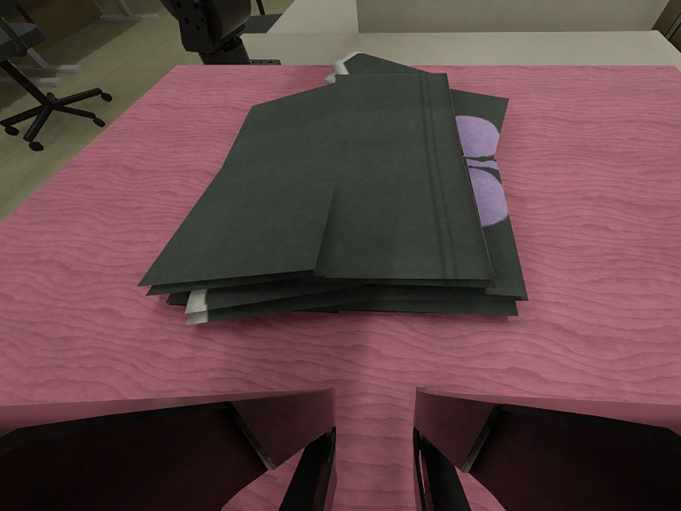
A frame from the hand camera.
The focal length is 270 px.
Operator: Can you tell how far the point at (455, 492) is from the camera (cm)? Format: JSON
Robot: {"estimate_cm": 5.5}
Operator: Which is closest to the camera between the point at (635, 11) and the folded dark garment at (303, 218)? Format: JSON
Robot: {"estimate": "folded dark garment at (303, 218)"}
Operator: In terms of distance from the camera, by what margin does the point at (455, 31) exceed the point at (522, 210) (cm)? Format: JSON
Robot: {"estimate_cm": 37.8}
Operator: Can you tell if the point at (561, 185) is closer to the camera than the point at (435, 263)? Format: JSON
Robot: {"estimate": false}
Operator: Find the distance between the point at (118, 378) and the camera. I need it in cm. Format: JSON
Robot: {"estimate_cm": 13.2}
